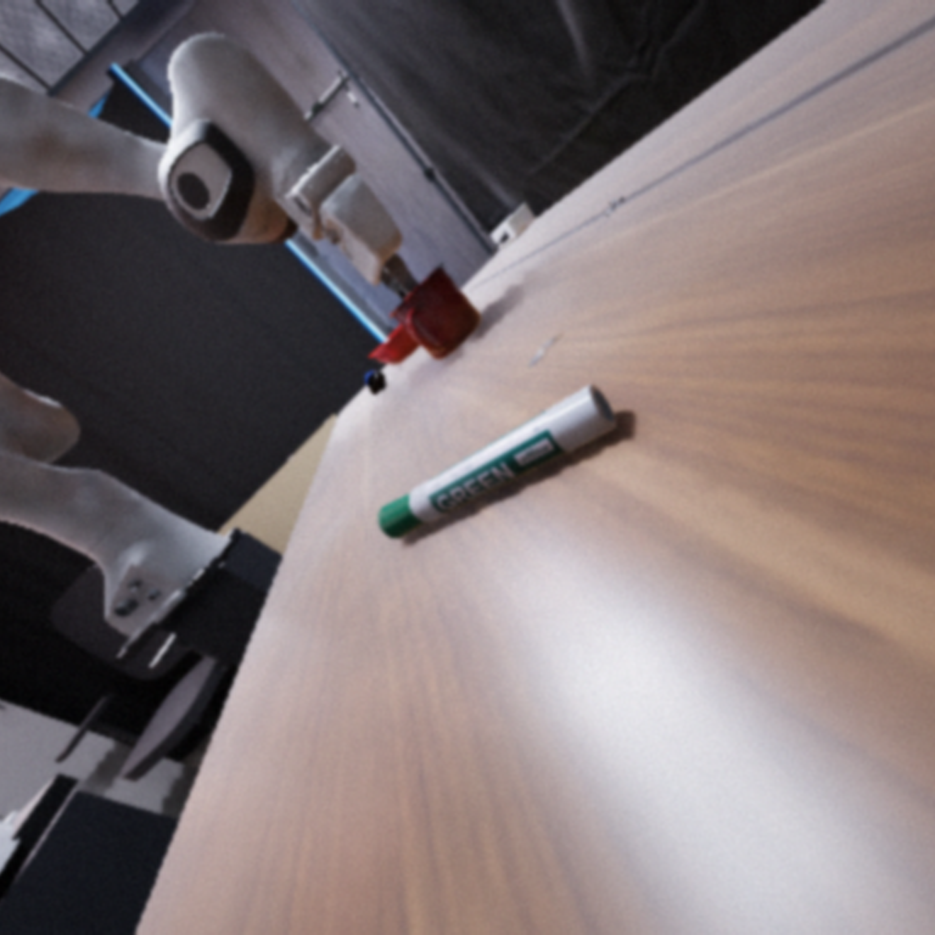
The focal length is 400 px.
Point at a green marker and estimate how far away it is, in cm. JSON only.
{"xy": [588, 407], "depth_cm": 13.0}
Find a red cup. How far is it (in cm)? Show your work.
Position in the image: (444, 315)
Endpoints: (415, 290), (467, 338)
Span in the image = √((467 − 415)² + (338 − 290)²) = 71 px
Actual span ≈ 7.8 cm
Depth = focal length × actual span / span in the image = 400 × 7.8 / 71 = 43.9 cm
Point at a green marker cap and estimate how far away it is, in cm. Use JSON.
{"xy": [402, 519], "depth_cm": 18.4}
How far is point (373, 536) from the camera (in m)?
0.232
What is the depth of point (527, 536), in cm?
13.0
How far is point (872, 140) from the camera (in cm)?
14.9
